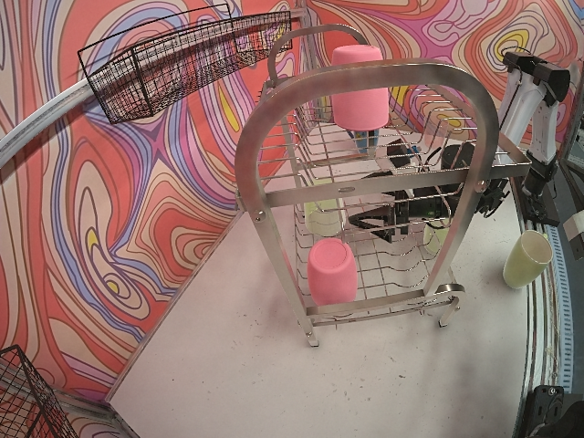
**Along the viewing direction, how far away is pixel (403, 326)? Answer in m. Reply in plain English.**
Measured from the camera, pixel (403, 326) is 0.390 meters away.

**depth from camera for the pink cup at (338, 272)
Answer in m. Reply in plain English.**
The z-distance from the camera to the pink cup at (338, 272) is 0.319 meters.

**So how much further back is pixel (566, 153) than the silver dish rack at (355, 79), then? Answer in m. Reply in plain English.**
The depth gap between the silver dish rack at (355, 79) and the farther pixel (566, 153) is 0.430 meters.

